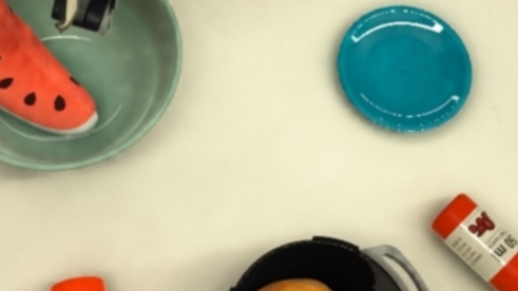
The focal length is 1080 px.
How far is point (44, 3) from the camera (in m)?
0.78
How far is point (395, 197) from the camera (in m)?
0.76
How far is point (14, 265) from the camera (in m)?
0.73
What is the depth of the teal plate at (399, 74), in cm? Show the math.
True size ~ 9.9 cm
Edges: (356, 21), (452, 116)
Size in pixels = sqrt((452 - 356)**2 + (116 - 21)**2) = 135 px
Distance from the camera = focal length * true size / size in pixels = 1080 * 9.9 / 135 = 79.2 cm
